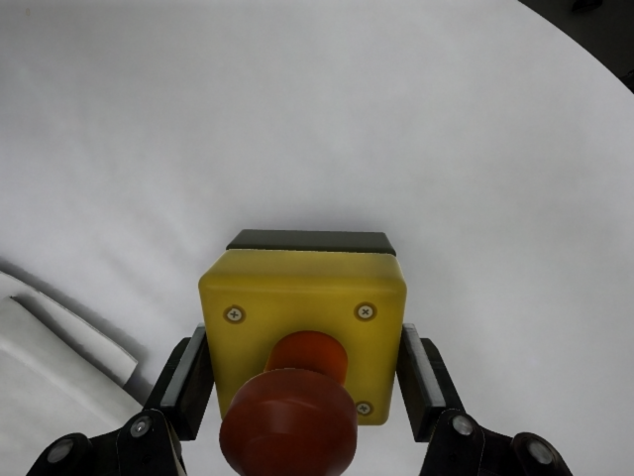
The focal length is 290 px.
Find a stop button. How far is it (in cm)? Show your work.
Position in the image: (325, 329)
Edges: (210, 352), (397, 352)
Size in pixels = 397 - 210 = 187 px
Actual size ≈ 7.0 cm
Depth = focal length · actual size / size in pixels = 290 · 7.0 / 187 = 10.9 cm
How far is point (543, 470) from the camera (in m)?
0.075
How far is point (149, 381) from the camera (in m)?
0.220
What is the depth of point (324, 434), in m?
0.072
